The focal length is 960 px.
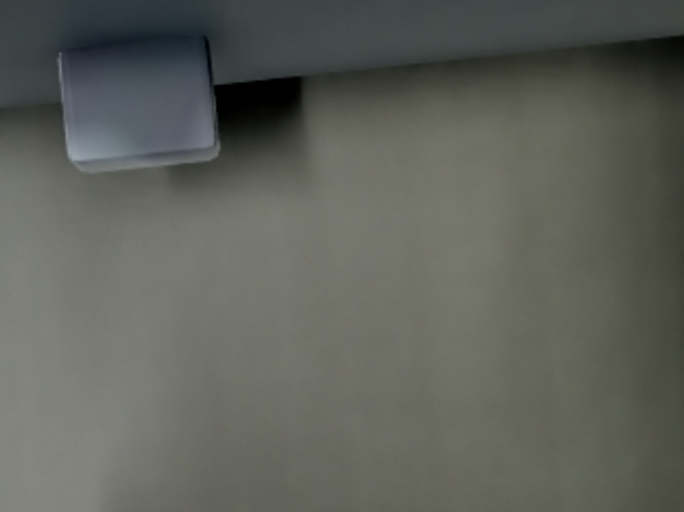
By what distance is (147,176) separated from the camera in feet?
0.47

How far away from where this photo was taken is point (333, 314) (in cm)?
14.3

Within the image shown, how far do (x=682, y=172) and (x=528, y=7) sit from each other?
43 mm

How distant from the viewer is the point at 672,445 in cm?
14.6

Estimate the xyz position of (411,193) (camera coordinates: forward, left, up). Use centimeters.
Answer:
(14.6, -1.0, 0.9)

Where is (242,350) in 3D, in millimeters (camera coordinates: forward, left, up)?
(141, 15, -14)

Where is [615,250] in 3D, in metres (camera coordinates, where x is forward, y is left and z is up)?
(0.148, -0.039, 0.000)

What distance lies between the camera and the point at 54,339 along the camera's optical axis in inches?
5.45

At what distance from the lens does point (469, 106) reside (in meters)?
0.15

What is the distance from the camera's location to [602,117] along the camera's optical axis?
0.492 feet

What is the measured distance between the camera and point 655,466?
0.478ft

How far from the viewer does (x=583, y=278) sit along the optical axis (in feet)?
0.48

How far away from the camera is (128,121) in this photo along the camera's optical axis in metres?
0.11

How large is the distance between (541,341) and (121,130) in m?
0.07
